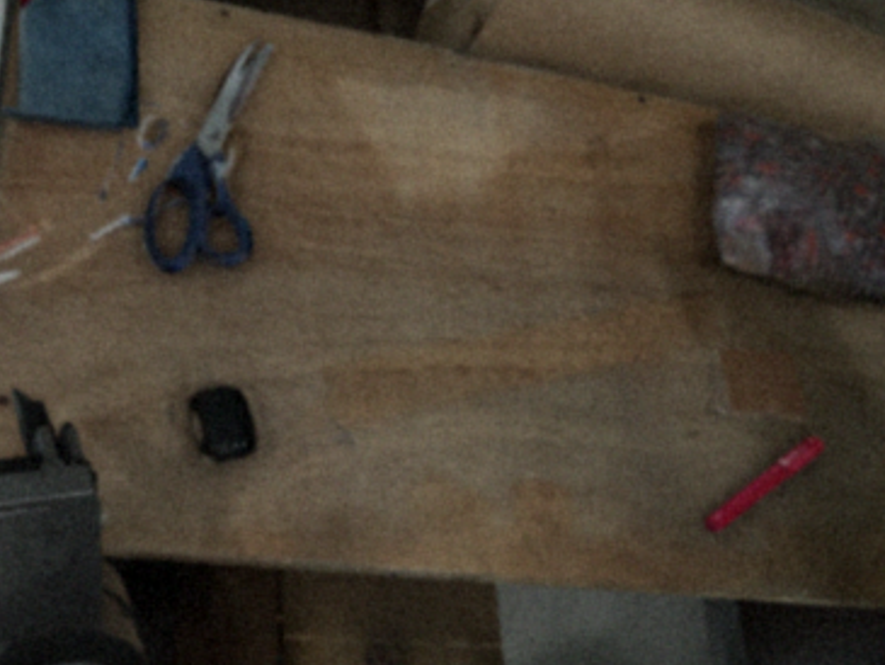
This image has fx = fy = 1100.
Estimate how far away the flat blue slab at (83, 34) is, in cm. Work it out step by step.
True size ≈ 9.0 cm
Edges: (19, 33), (137, 36)
Apparent size = √((137 - 19)² + (36 - 33)²) = 118 px
Distance = focal length · true size / apparent size = 1100 · 9.0 / 118 = 83.9 cm
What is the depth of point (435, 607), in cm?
111.7
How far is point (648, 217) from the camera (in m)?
0.94
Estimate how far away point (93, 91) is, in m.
0.80
